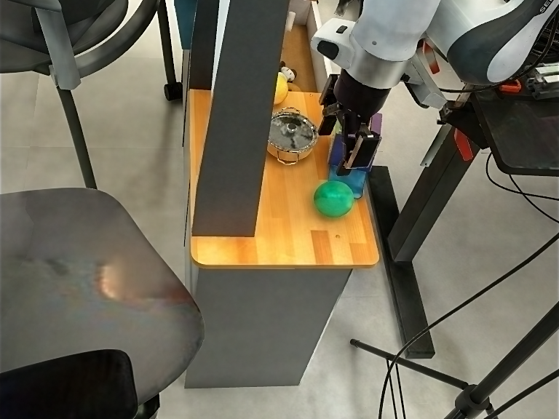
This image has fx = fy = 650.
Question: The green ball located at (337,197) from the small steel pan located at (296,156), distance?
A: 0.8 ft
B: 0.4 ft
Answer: B

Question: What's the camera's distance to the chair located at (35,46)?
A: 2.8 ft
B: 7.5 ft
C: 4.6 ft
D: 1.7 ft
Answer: C

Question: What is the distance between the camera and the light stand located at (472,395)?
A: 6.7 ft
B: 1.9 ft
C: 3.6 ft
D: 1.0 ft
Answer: C

